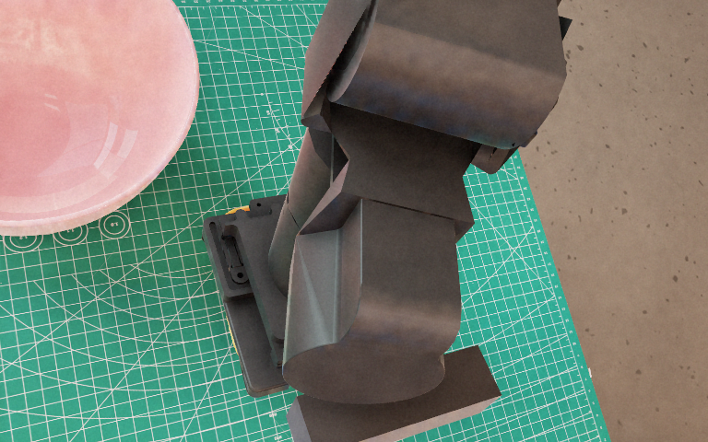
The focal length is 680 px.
(1) In this picture, how far from the camera is the spot at 687,110? I need it in millimeters.
Solution: 1778
(2) I'd like the distance from the camera to the spot at 374,368. I need it in millimeters.
Solution: 233
(3) How far away does the spot at 59,174 sit from the point where this was shot? I need it in millimeters.
Solution: 456
